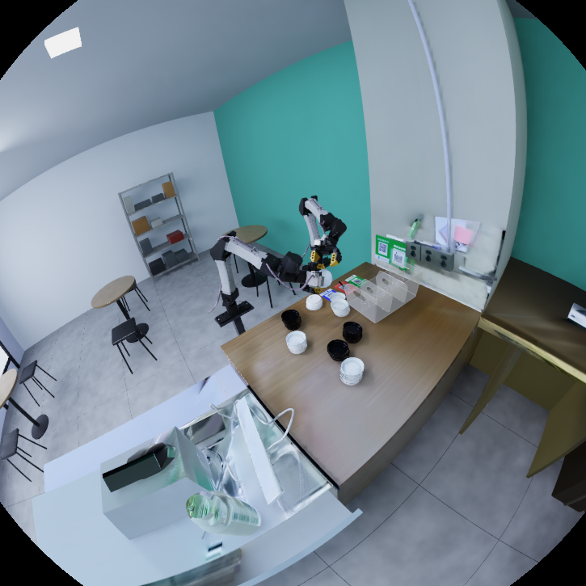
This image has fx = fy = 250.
Query: Say which is more distant from the camera: the clear bottle at pixel column 234, row 520 or the clear divided organizer at pixel column 398, row 292.
Result: the clear divided organizer
Query: Say which is nearer to the lens: the white slab at pixel column 263, row 467 or the white counter appliance at pixel column 165, row 479.
Result: the white counter appliance
Query: Under 500 millimeters from the camera, the grey socket box at pixel column 414, row 253?
Result: no
Query: What's the distance from my viewpoint to the point at column 261, row 345? Use millimetres.
Result: approx. 1094 millimeters
Query: I need to know if the point at column 324, row 247 is closer than 3000 millimeters to the camera.
Result: yes
Query: Which one is less deep in the scene, the point at column 171, row 420 or the point at column 303, row 474?
Result: the point at column 303, row 474
